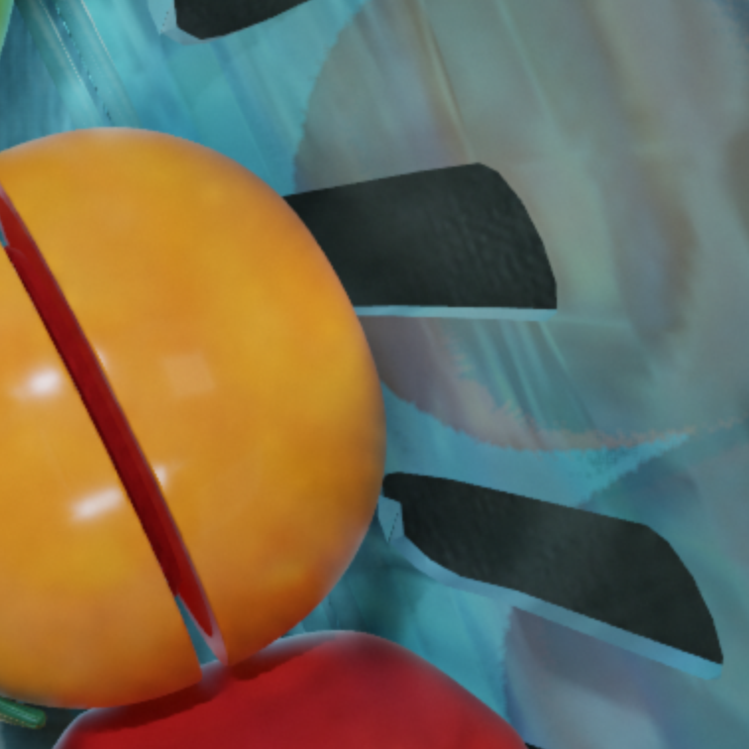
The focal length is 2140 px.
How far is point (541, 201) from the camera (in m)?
0.163
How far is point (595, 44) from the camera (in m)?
0.139
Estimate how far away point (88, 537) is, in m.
0.193
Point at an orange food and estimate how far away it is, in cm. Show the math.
Pixel: (214, 407)
Opposite edges: (107, 127), (332, 588)
Apparent span = √((332 - 107)² + (588 - 127)²) = 513 px
Physical span ≈ 5.0 cm
Depth = focal length × physical span / apparent span = 2140 × 5.0 / 513 = 20.9 cm
